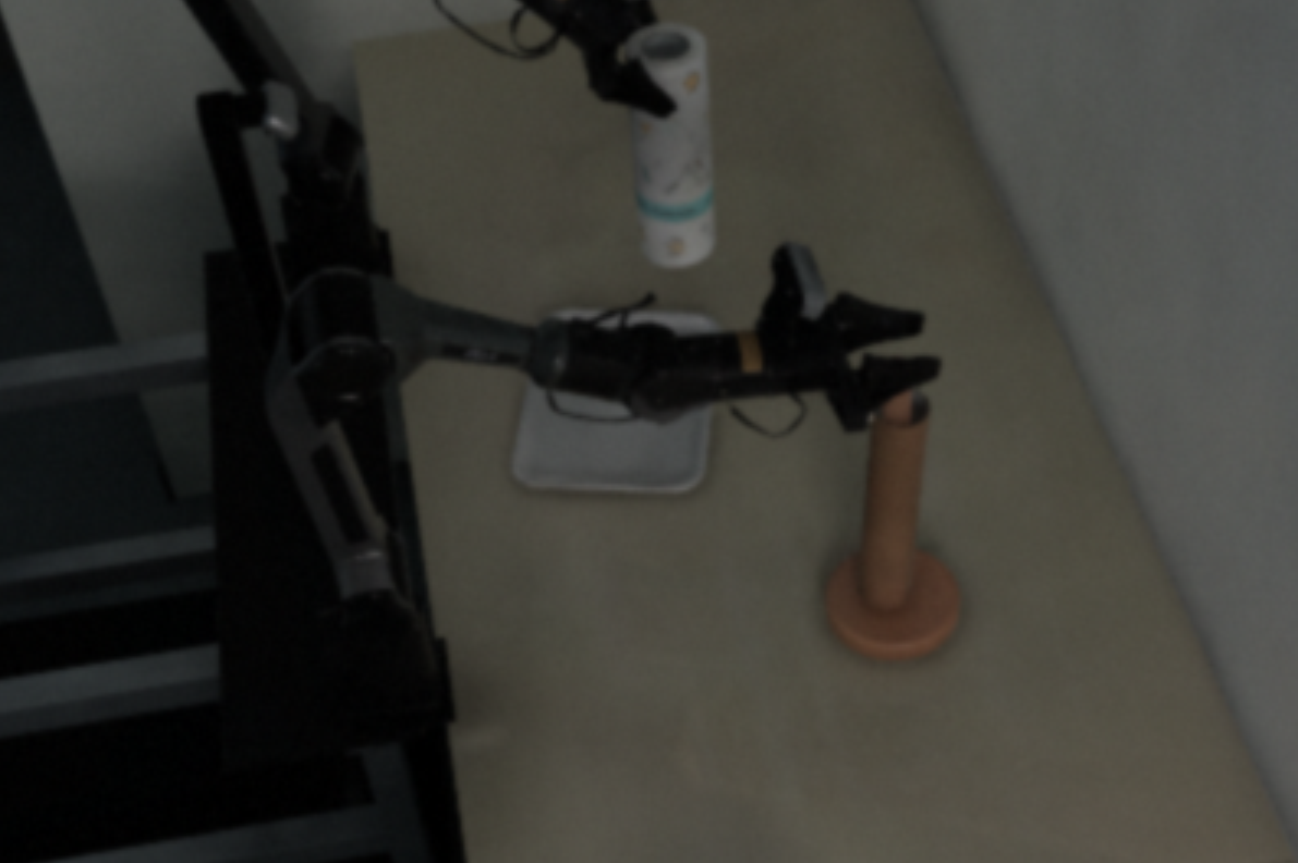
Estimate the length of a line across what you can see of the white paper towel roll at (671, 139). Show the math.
Real span ≈ 25.8 cm
Edge pixels: (663, 23), (680, 267)
Span in pixels = sqrt((680 - 663)^2 + (267 - 23)^2) = 245 px
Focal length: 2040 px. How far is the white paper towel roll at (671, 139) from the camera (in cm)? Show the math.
Distance from the camera = focal length * real span / span in pixels = 2040 * 25.8 / 245 = 214.8 cm
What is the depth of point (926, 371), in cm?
167.2
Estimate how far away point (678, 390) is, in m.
1.629
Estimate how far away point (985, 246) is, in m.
2.287
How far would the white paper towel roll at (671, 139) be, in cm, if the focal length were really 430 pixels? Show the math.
Distance from the camera = focal length * real span / span in pixels = 430 * 25.8 / 245 = 45.3 cm
